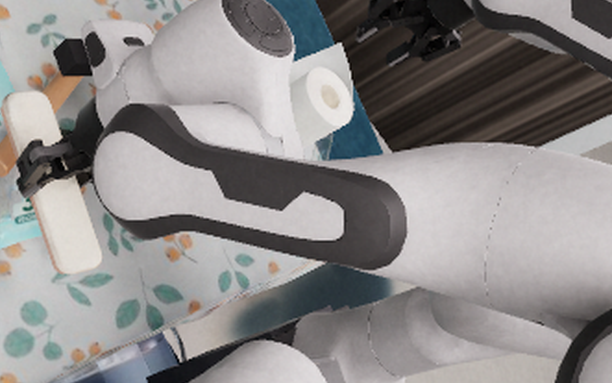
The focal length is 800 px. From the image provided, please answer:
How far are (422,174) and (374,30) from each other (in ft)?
2.037

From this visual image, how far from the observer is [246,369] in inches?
23.40

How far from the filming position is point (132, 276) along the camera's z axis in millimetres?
1005

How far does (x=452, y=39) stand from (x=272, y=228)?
649 mm

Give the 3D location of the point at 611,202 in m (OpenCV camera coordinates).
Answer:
(0.173, 0.007, 0.446)

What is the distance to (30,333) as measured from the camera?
88.7 cm

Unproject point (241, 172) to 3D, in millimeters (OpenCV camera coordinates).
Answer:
(-42, -11, 529)

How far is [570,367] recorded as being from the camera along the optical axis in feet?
1.234

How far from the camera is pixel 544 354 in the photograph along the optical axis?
0.859 metres

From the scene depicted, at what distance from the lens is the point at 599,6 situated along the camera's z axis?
776mm

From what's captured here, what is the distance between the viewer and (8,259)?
2.962ft

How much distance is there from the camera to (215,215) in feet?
1.783

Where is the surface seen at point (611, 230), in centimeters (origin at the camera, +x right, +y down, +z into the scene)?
(17.0, 2.2, 43.8)

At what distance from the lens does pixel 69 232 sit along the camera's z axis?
2.735 feet
